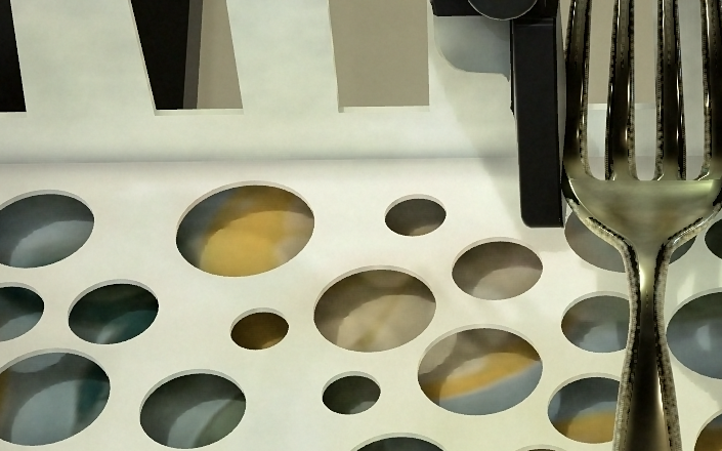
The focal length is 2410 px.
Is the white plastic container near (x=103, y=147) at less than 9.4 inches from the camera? No
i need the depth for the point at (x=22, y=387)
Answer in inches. About 17.9 inches
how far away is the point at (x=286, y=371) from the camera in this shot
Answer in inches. About 17.1 inches
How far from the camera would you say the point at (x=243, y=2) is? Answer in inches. About 18.0 inches
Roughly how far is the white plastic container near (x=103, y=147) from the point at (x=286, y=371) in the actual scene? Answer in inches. About 2.8 inches
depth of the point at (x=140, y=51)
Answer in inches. About 18.4 inches
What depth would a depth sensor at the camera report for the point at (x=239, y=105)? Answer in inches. About 66.0 inches
